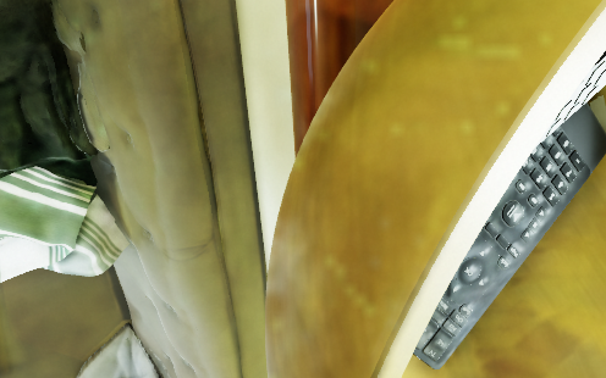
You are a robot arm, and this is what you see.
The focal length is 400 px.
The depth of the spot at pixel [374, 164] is 0.067m.
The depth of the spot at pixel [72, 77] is 0.621m.
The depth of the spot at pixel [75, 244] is 0.601m.
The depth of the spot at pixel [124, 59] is 0.472m.
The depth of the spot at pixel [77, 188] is 0.623m.
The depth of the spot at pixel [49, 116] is 0.596m.
